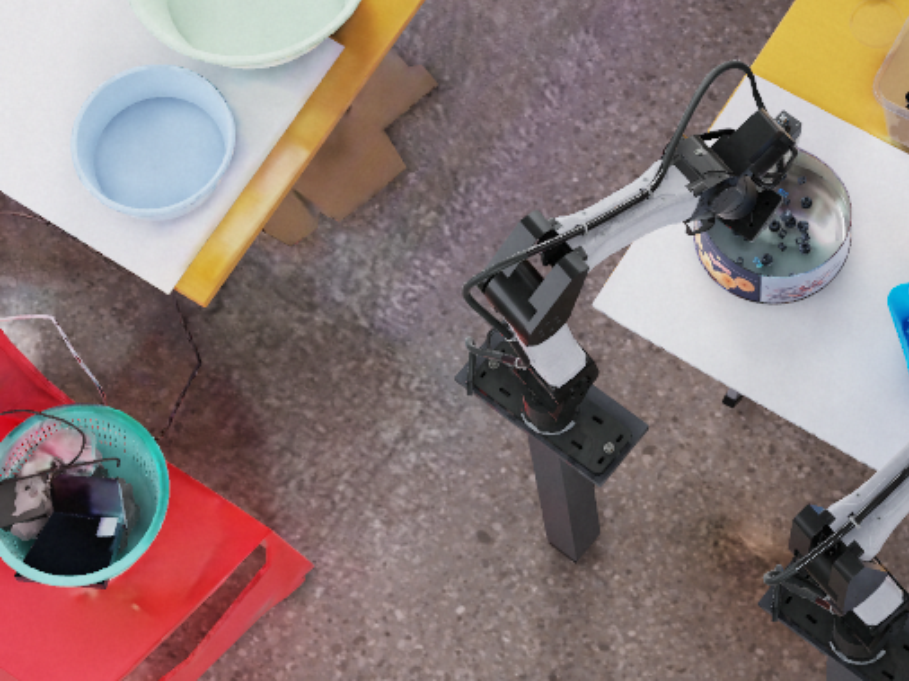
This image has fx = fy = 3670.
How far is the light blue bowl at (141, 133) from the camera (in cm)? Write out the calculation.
Actual size ≈ 20.7 cm
Opposite edges: (117, 211), (188, 69)
Apparent size = √((188 − 117)² + (211 − 69)²) = 159 px
Distance = focal length × actual size ÷ apparent size = 3670 × 20.7 ÷ 159 = 477.8 cm
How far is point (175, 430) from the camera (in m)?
4.996
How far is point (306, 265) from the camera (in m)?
5.077
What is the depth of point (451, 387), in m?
4.986
